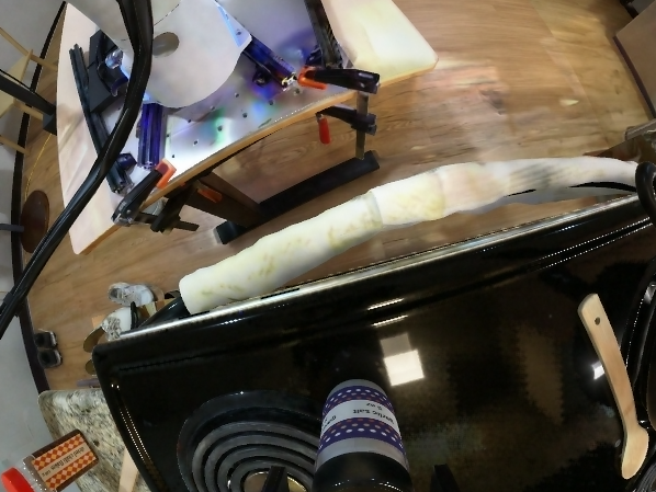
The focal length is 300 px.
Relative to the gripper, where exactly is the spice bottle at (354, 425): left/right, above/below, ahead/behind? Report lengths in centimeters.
left by 0.2; up by 2.6; forward by 0.8
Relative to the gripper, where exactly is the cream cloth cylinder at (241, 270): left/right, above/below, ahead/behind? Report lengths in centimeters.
left by 10.3; up by 10.1; forward by 13.5
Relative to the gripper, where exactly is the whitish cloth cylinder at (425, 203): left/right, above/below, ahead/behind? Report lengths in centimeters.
right by 6.0; up by 15.9; forward by 12.6
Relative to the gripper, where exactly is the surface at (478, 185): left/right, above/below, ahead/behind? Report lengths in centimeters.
right by 11.1; up by 17.6; forward by 12.2
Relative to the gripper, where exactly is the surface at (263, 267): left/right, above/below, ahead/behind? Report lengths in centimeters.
left by 8.2; up by 10.3; forward by 13.7
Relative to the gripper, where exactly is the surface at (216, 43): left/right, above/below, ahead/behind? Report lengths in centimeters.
left by 16.9; up by 37.8; forward by 14.9
